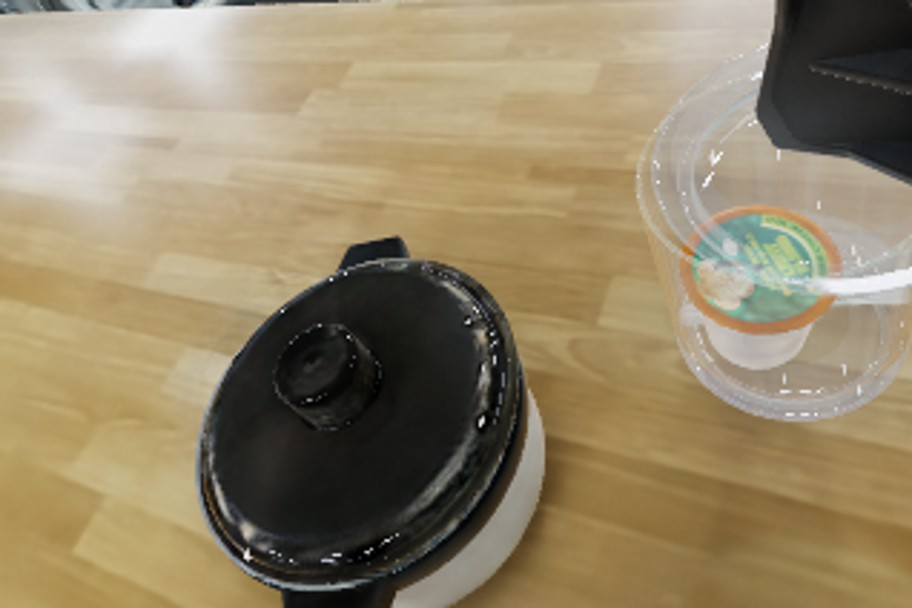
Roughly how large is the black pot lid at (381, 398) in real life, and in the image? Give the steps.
Actual size ≈ 12.1 cm
Endpoints: (229, 551), (488, 292)
Size in pixels = sqrt((488 - 229)^2 + (551 - 292)^2) = 366 px
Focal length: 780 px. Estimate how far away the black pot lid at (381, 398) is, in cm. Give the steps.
Distance from the camera = focal length * actual size / size in pixels = 780 * 12.1 / 366 = 25.8 cm
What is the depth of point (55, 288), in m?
0.48
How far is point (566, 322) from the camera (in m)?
0.35
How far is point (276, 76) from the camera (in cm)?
55.4
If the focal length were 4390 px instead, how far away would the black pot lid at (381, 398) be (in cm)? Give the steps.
Distance from the camera = focal length * actual size / size in pixels = 4390 * 12.1 / 366 = 145.1 cm
